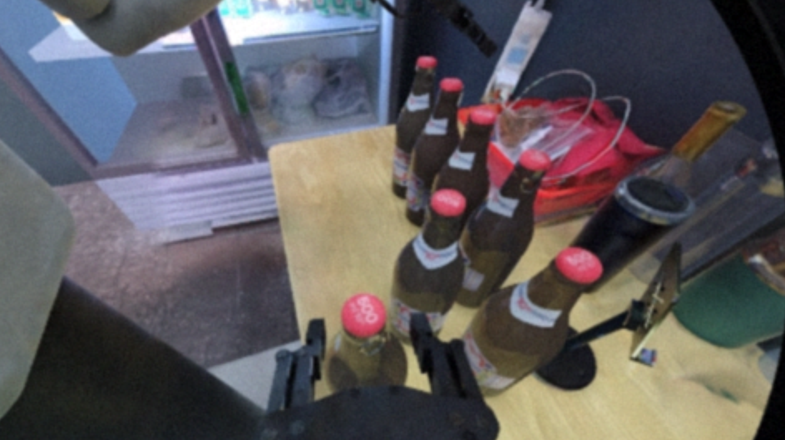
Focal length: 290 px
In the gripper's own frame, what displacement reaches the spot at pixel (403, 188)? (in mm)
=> right: 92, then down: 25, then forward: 412
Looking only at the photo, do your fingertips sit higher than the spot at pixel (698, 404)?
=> yes
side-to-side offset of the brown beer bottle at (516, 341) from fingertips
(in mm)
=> right: 128
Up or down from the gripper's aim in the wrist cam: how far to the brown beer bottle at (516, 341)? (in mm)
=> down: 59
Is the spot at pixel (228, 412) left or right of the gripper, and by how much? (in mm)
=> left: 192
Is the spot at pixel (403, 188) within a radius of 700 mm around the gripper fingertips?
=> yes
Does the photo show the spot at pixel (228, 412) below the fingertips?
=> yes
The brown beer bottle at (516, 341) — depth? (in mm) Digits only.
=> 246
